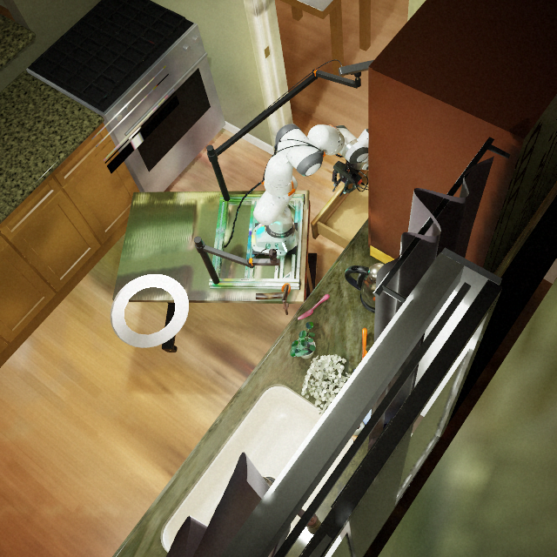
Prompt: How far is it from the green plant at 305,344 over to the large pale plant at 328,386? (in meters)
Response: It comes to 0.19 metres.

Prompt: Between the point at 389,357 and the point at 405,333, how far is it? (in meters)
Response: It's about 0.06 metres.

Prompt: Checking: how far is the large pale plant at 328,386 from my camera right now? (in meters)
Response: Around 2.58 metres.

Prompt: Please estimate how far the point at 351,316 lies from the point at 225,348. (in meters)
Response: The distance is about 1.19 metres.

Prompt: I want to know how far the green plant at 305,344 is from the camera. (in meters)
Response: About 2.63 metres.

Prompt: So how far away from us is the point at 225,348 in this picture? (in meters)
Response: I'd estimate 3.81 metres.

